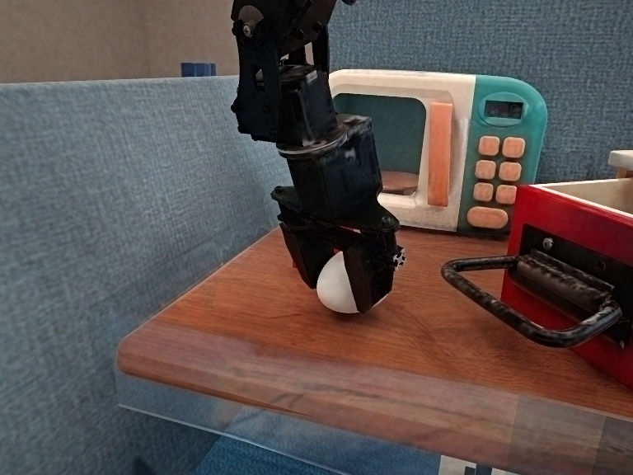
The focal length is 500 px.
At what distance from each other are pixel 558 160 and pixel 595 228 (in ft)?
1.020

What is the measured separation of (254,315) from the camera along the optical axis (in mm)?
328

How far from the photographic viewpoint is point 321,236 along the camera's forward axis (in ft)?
1.020

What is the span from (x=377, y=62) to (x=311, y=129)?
36.3cm

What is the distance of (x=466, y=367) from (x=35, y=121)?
1.035 feet

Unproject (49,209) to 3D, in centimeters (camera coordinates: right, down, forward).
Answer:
(-17.8, -1.8, 33.4)

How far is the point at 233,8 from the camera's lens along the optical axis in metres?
0.229

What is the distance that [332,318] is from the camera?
32.6cm

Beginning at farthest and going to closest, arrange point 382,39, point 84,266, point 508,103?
point 382,39 → point 508,103 → point 84,266

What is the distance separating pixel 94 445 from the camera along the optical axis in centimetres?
34.9

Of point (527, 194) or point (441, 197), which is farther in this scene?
point (441, 197)

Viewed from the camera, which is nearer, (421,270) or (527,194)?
(527,194)

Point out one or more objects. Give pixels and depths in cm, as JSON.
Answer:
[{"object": "wooden drawer", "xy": [541, 287], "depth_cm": 29.5}]

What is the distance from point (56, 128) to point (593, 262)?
0.355 meters

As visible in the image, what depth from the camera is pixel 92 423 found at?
1.144 feet

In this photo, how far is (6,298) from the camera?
0.970 feet

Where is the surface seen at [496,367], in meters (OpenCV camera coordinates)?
(0.100, 0.072, 0.277)

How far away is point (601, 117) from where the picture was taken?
0.521m
